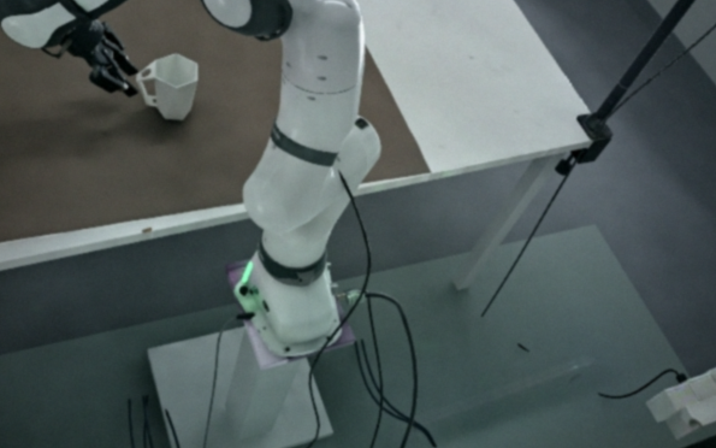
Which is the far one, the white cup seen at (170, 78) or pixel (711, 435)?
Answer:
pixel (711, 435)
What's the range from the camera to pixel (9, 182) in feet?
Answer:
4.1
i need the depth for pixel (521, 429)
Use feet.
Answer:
6.8
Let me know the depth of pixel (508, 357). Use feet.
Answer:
7.2
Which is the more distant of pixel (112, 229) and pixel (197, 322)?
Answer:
pixel (197, 322)
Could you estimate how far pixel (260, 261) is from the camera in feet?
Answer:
4.3
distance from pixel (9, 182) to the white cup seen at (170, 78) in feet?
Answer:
1.1
